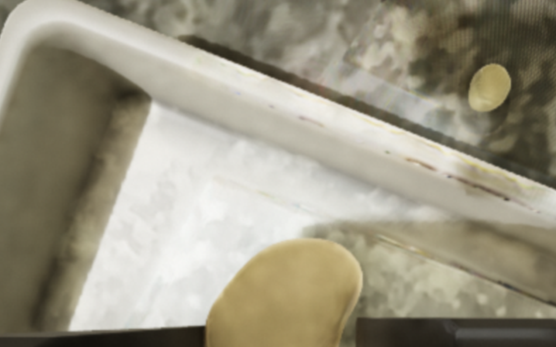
Input: Compare the depth of the spot at (14, 59) and the spot at (273, 241); which is closer to the camera? Reply in plain English.
Output: It's the spot at (14, 59).
Input: From where this photo was taken, how far away is the spot at (23, 72)? (in millimetres) Reply in plain English.
Output: It's roughly 107 mm from the lens.
Input: How much farther from the camera is the spot at (302, 232) than the spot at (33, 78)? (in millimetres) Reply in plain English.
Output: The gap is 26 mm.
Input: Judge whether the spot at (479, 127) lies more than 70 mm away from the camera.
Output: yes
Input: Can you estimate how far the spot at (33, 78) is from the spot at (23, 72)? (in millimetres) Reply in plain English.
Output: Approximately 3 mm.
Input: how far away is the spot at (479, 127) from the spot at (435, 285)
(in millimetres) Reply in plain English.
Output: My estimate is 61 mm.
Input: In this picture, how far from the camera is the spot at (435, 285)? (in millimetres) Reply in plain English.
Output: 132 mm, roughly.
